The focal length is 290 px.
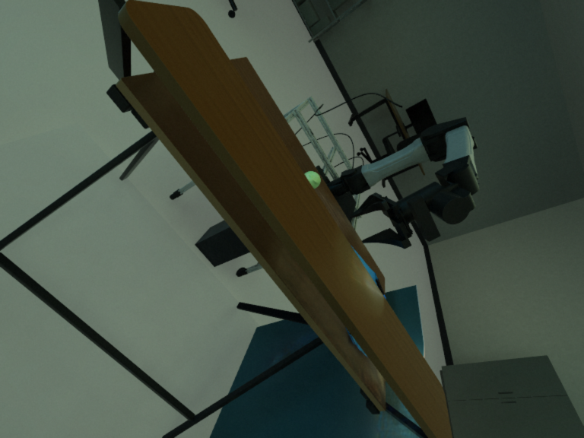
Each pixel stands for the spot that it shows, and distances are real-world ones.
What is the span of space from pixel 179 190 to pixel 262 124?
952mm

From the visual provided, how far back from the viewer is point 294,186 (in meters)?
0.381

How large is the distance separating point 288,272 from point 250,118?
0.925 ft

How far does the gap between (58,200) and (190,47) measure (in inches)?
21.51

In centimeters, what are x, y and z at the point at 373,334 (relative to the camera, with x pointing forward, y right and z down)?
(41.5, 11.9, 16.7)

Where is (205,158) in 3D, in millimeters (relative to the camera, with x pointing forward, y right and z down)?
(449, -136, -95)

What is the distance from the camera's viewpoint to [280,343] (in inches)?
47.15

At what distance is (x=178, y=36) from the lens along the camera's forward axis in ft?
0.953

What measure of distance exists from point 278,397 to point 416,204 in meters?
0.817

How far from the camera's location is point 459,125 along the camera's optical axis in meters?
0.769

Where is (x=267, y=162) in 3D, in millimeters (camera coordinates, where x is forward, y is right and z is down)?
(345, -30, -68)

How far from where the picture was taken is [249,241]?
0.464 metres

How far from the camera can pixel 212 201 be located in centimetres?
43.9

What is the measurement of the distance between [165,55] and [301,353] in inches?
32.40

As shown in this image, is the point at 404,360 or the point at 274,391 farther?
the point at 274,391

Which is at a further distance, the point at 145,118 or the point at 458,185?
the point at 458,185

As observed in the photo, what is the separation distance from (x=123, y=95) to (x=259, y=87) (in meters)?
0.397

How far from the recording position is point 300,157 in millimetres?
764

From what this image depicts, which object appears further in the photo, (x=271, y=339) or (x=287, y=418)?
(x=271, y=339)

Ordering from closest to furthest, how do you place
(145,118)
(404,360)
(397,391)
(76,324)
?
(145,118), (397,391), (404,360), (76,324)

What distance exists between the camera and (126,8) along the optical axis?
0.801ft

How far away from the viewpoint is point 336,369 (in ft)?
3.030

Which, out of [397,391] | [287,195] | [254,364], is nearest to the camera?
[287,195]
